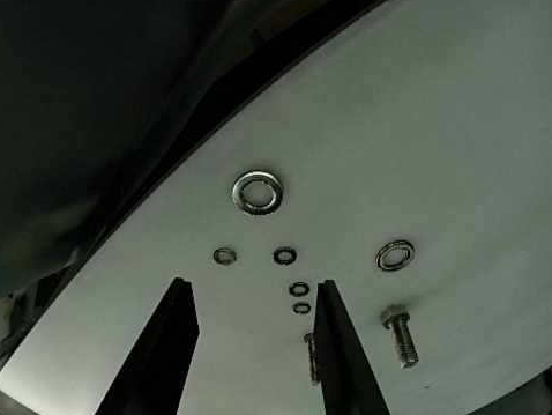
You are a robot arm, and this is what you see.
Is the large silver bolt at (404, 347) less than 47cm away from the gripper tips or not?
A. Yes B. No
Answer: A
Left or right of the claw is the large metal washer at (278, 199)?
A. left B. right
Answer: B
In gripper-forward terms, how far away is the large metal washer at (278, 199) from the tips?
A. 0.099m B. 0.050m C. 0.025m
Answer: A
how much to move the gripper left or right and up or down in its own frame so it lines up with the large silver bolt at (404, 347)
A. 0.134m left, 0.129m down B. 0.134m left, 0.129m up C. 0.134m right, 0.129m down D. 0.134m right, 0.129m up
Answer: C
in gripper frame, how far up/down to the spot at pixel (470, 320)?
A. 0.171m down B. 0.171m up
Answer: A
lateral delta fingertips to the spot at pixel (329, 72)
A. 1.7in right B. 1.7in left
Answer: A
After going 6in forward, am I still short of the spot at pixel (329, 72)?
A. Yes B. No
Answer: B
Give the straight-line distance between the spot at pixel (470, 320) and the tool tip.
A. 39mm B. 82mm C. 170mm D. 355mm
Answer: D
